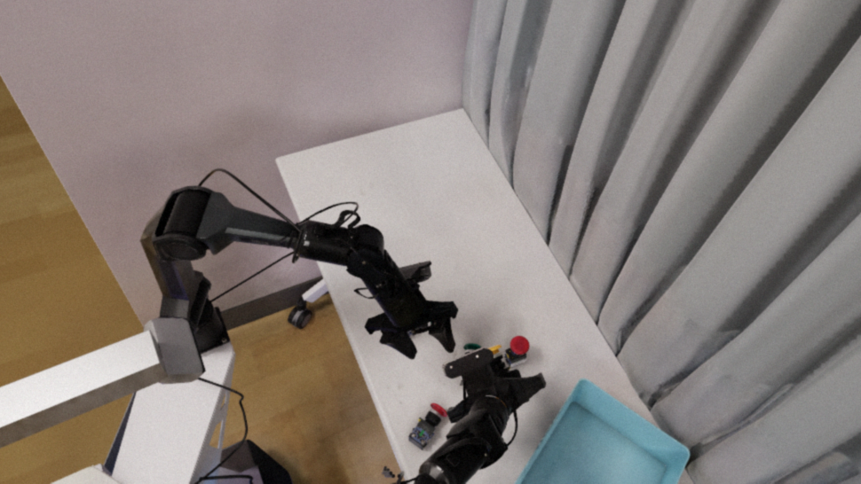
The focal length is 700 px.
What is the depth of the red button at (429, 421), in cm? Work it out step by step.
Actual size ≈ 8.0 cm
Edges: (414, 444), (440, 406)
Size in the image = sqrt((440 - 414)^2 + (444 - 406)^2) = 46 px
Distance from the camera = focal length * actual size / size in the image = 700 * 8.0 / 46 = 121.7 cm
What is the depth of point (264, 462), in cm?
176.2
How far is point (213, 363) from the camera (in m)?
1.297
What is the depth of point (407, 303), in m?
1.098
